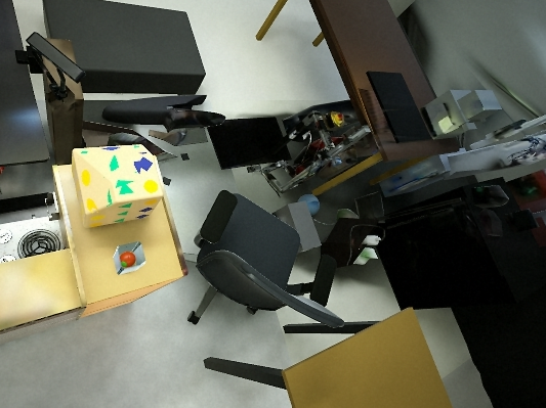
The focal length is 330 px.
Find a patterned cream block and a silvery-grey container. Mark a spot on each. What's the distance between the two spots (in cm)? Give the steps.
Patterned cream block: at (112, 197), depth ≈ 77.3 cm
Silvery-grey container: at (140, 259), depth ≈ 85.5 cm
Offset in the image plane ≈ 16.2 cm
Depth offset = 85.5 − 77.3 = 8.2 cm
Distance = √(offset in the image plane² + depth offset²) = √(16.2² + 8.2²) = 18.2 cm
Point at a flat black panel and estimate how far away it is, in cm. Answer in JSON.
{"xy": [238, 140], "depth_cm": 248.8}
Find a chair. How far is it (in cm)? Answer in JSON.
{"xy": [253, 255], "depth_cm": 167.8}
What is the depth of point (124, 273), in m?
0.893
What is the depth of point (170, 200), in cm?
210.5
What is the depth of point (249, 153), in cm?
249.2
